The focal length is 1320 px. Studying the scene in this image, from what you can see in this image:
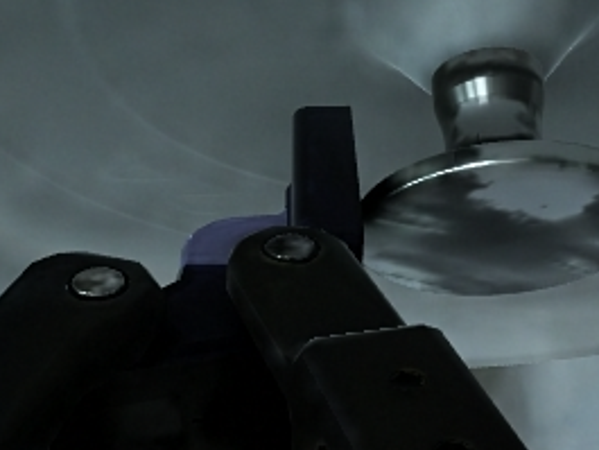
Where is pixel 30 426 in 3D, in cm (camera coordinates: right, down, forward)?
(-2.1, 1.6, 10.2)

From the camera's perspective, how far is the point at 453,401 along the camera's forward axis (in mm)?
96

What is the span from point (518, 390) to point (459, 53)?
538 mm

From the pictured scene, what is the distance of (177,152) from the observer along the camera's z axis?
0.21 m

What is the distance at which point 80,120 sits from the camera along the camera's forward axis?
0.20m

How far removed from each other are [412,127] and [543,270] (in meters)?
0.04

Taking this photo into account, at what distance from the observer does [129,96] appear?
0.19 m

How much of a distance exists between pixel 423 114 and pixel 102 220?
0.195 ft

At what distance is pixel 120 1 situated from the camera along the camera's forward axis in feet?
0.56

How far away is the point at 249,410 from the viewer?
12.5cm

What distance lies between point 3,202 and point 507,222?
0.310ft

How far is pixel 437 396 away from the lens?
97 mm

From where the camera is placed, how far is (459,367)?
0.330 ft

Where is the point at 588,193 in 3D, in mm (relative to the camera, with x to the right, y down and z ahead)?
(32, -3, 149)

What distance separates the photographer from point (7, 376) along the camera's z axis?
10.6 centimetres

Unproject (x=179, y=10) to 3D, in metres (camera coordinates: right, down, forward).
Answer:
(-0.016, -0.028, 0.173)
